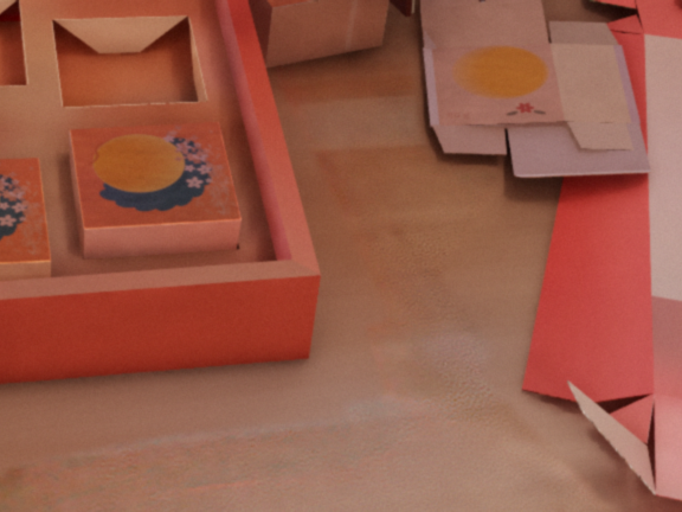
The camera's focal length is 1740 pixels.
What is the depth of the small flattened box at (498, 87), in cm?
111.4
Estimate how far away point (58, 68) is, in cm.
108.5
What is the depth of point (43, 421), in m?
0.883
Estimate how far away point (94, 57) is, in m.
1.096
